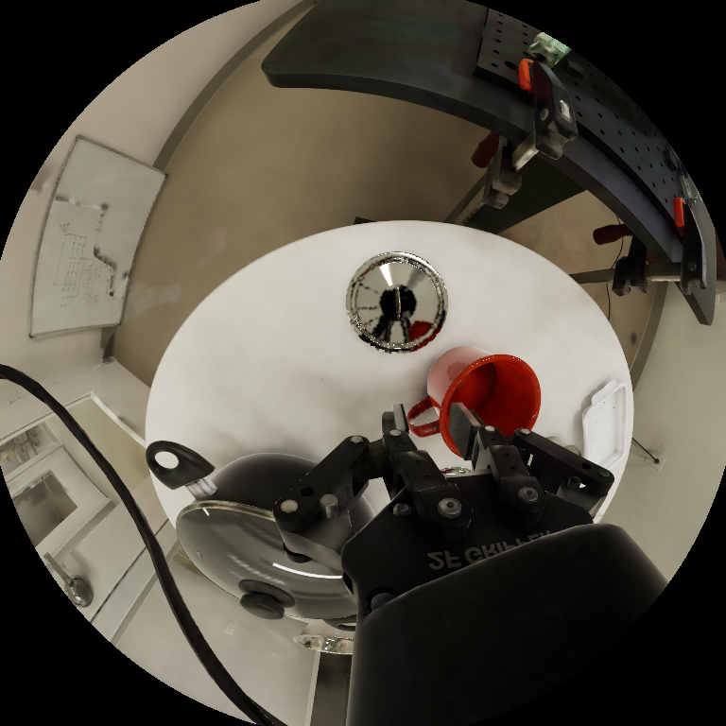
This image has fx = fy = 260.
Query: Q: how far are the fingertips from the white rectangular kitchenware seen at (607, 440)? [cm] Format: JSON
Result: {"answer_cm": 37.8}
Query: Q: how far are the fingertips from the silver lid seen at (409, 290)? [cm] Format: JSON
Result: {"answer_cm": 12.8}
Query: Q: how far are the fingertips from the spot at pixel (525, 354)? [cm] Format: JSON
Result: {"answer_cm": 17.0}
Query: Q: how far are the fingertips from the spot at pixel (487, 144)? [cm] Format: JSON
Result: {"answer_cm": 27.9}
